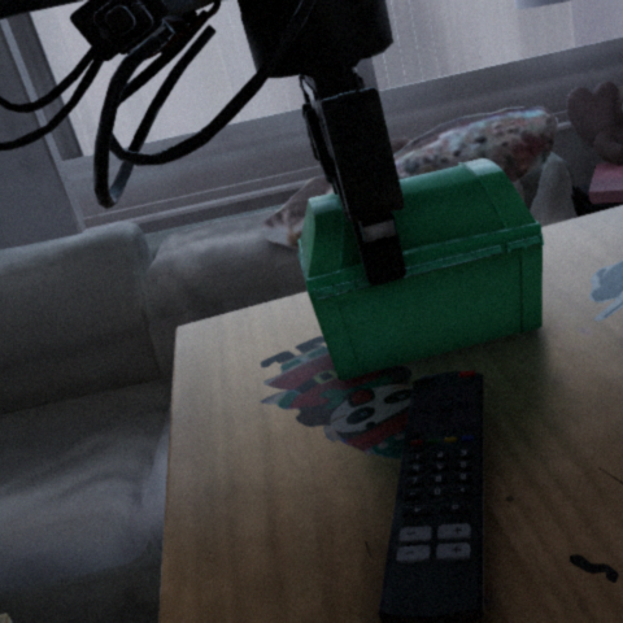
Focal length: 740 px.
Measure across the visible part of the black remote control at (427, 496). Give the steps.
Actual size ≈ 3.7 cm
Edge pixels: (396, 496), (484, 496)
Size in the image = 484 − 396 = 88 px
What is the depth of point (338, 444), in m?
0.38
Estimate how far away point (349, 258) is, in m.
0.41
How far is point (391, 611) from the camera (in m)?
0.26
